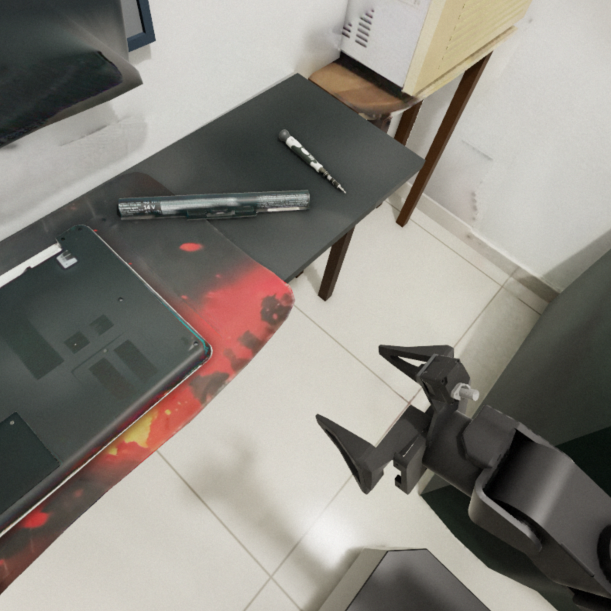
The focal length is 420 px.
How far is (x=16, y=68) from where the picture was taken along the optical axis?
14.47 inches

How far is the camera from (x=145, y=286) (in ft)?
1.73

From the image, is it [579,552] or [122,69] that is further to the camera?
[122,69]

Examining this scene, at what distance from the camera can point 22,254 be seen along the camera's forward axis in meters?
0.55

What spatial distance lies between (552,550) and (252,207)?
52.7 centimetres

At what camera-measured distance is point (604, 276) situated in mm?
1116

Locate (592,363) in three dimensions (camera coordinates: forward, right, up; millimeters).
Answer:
(772, 526, -107)

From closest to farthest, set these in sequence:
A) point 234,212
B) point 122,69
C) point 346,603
point 122,69 → point 234,212 → point 346,603

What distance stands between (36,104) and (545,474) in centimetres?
54.4

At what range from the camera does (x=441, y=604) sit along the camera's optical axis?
0.85m

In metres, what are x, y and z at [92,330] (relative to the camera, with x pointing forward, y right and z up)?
(0.492, -0.251, -0.029)

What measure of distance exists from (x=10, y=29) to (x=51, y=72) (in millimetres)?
47

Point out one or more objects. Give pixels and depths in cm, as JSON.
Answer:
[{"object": "black laptop battery", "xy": [186, 207], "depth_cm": 60.7}]

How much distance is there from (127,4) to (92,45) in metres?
0.13

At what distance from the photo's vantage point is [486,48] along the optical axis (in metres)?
0.99

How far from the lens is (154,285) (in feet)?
1.83

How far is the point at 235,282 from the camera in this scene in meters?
0.57

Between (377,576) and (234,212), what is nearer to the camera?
(234,212)
